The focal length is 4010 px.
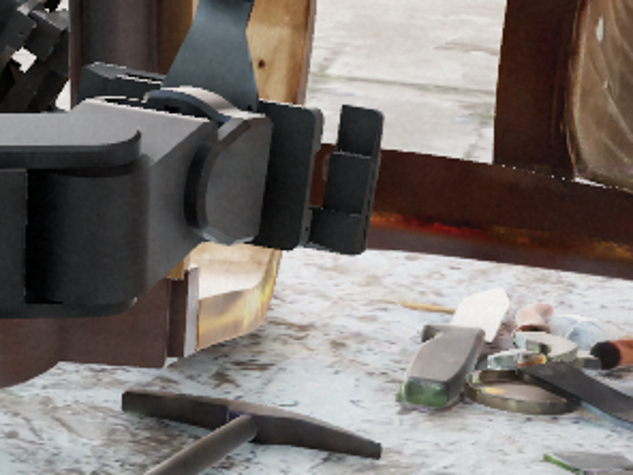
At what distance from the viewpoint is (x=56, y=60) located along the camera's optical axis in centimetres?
225.8

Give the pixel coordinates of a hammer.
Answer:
[279,428]

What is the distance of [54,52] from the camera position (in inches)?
88.84

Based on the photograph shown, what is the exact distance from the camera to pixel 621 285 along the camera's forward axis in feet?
8.56

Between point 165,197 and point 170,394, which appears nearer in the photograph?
point 165,197

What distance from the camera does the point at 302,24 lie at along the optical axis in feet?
8.10

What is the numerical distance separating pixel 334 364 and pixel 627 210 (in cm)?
22.9

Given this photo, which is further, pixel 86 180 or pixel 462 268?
pixel 462 268

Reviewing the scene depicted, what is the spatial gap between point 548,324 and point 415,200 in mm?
111

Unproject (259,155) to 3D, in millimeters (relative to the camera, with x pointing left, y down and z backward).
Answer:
(25, -37, -1781)

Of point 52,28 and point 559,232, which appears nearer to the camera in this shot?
point 52,28

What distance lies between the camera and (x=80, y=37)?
202.7 centimetres

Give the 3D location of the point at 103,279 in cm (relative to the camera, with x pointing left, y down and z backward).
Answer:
(8.9, 1.7, -168.0)

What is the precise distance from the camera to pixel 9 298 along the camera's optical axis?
1.68 metres

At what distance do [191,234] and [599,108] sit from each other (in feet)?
2.47

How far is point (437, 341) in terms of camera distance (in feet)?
7.68

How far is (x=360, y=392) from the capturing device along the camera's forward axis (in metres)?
2.27

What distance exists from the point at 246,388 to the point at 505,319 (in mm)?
279
